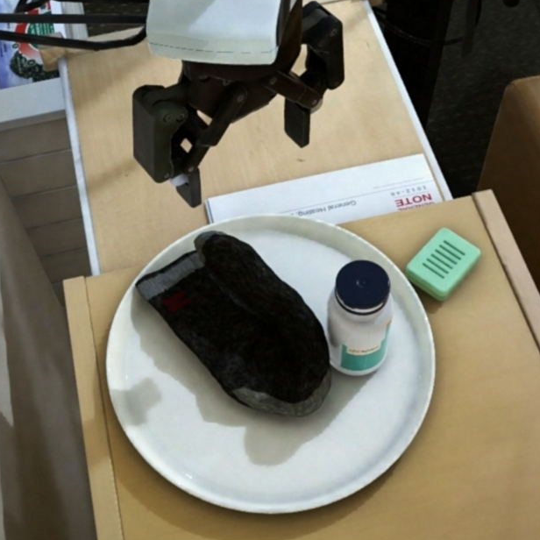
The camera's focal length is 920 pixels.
**Question:** Find the distance between the black sock located at [273, 322] and the camera. Answer in mm. Answer in a sentence.
**Answer:** The black sock located at [273, 322] appears at a camera distance of 740 mm.

**Question:** Find the distance between the point at [63, 472] and the camera. Answer in mm. Answer in a sentence.
**Answer:** The point at [63, 472] appears at a camera distance of 1141 mm.

**Question:** Find the distance between the mint-green rounded block located at [444, 271] and the camera. Answer in mm. Answer in a sentence.
**Answer:** The mint-green rounded block located at [444, 271] appears at a camera distance of 780 mm.

**Question:** Find the distance between the point at [54, 507] and the camera. Answer in mm. Answer in a sentence.
**Answer:** The point at [54, 507] appears at a camera distance of 1039 mm.

**Question:** Find the distance between the point at [101, 195] and the camera. Answer in mm. Answer in a sentence.
**Answer:** The point at [101, 195] appears at a camera distance of 896 mm.

**Question:** Find the distance between the point at [238, 71] and the camera. Answer in mm. Answer in a sentence.
**Answer:** The point at [238, 71] appears at a camera distance of 520 mm.

